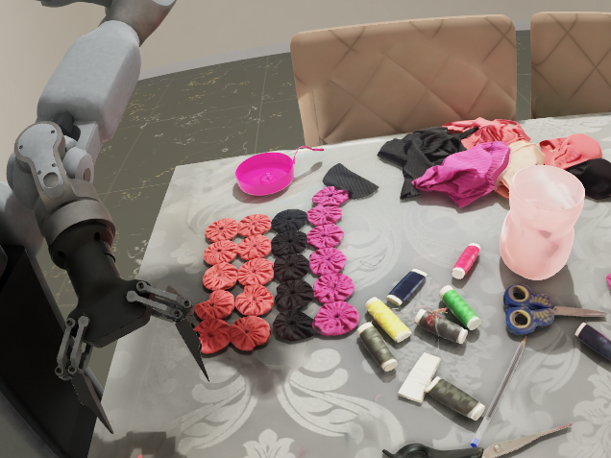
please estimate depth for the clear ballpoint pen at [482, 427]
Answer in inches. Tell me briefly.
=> The camera sees the clear ballpoint pen at [482, 427] at a depth of 15.0 inches.
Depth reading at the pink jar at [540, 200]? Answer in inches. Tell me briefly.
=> The distance between the lens and the pink jar at [540, 200] is 20.7 inches.
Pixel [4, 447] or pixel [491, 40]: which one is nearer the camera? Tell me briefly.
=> Looking at pixel [4, 447] and pixel [491, 40], what sits nearer the lens is pixel [4, 447].
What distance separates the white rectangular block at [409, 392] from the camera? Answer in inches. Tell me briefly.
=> The camera is separated from the white rectangular block at [409, 392] by 16.9 inches.
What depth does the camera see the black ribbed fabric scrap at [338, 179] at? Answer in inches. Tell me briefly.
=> The depth of the black ribbed fabric scrap at [338, 179] is 28.7 inches.
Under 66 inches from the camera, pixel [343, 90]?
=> yes
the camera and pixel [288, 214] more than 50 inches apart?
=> no
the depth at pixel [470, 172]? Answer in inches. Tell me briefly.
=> The camera sees pixel [470, 172] at a depth of 25.2 inches.
